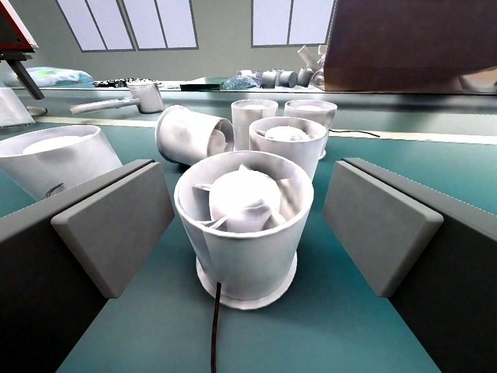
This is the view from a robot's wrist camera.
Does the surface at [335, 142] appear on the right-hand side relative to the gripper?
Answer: Yes
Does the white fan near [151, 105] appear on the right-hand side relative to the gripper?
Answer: No
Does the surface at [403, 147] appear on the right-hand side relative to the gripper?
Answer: Yes
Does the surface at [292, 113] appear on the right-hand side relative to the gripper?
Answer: Yes
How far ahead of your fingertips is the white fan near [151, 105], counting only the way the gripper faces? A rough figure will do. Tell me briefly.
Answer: Estimated 32 cm.
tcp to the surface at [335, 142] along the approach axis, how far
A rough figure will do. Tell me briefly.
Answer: That'd be 16 cm.
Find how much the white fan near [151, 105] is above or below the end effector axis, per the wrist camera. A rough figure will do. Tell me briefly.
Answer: The white fan near [151, 105] is 4 cm up.
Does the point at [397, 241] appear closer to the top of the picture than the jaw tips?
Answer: No.
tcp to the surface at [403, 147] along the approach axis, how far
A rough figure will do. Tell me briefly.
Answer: 14 cm or so.
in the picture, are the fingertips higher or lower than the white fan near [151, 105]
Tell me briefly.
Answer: In the picture, the fingertips appear lower than the white fan near [151, 105].
